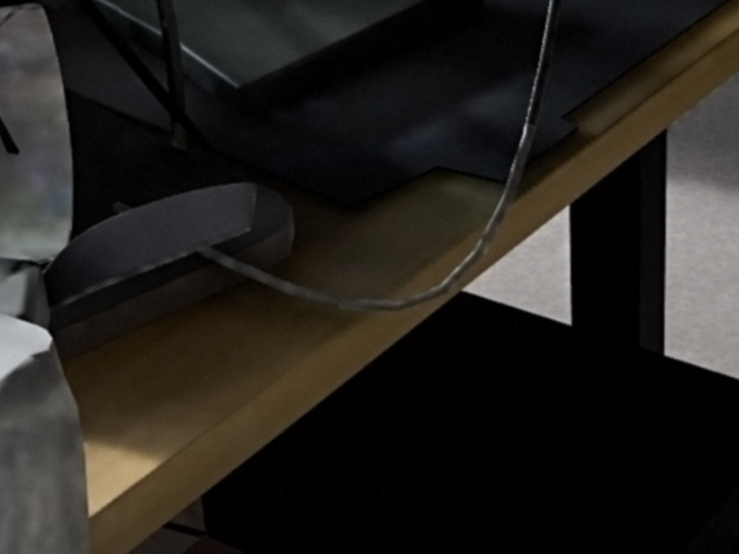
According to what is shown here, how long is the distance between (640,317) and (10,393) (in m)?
1.156

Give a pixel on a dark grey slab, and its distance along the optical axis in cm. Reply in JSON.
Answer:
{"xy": [250, 35], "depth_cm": 84.0}

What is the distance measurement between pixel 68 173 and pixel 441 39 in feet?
0.810

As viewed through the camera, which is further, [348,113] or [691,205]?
[691,205]

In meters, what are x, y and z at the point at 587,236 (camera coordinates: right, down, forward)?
(0.188, -0.034, 1.589)

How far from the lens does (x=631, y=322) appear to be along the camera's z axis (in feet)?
5.261

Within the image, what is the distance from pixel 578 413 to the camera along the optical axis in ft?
5.042

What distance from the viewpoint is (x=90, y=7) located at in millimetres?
707

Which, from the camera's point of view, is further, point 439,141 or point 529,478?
point 529,478

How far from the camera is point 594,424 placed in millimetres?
1522

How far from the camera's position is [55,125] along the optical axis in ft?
2.254

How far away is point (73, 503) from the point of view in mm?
513

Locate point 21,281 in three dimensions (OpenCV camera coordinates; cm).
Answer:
(-10.2, 0.1, 55.3)

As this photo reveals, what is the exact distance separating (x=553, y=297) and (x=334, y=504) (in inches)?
26.90

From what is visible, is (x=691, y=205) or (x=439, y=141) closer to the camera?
(x=439, y=141)

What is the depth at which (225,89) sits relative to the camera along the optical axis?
0.806 m

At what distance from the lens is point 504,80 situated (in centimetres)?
82.2

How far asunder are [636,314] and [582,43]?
770 millimetres
